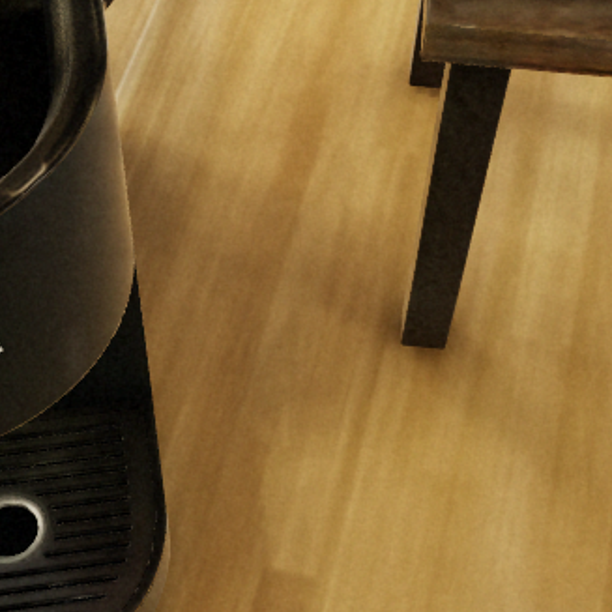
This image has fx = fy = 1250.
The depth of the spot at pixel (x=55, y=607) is 45.2 cm.
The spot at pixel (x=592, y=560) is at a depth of 50.4 cm.
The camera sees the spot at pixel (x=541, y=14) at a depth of 39.7 cm.
